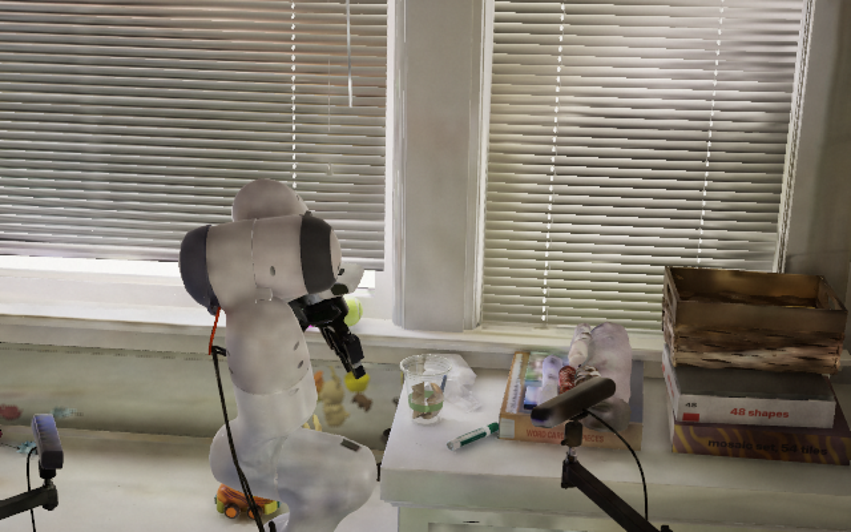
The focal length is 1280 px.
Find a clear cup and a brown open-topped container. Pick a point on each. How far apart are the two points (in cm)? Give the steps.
Clear cup: pixel (428, 381), depth ≈ 226.0 cm
Brown open-topped container: pixel (714, 331), depth ≈ 226.8 cm
Difference across the image ≈ 51.6 cm
Depth difference = 226.8 - 226.0 = 0.8 cm
Total distance = sqrt(difference across the image^2 + depth difference^2) = sqrt(51.6^2 + 0.8^2) = 51.6 cm
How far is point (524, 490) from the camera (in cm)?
213.9
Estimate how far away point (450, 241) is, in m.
2.48
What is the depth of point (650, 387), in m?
2.48
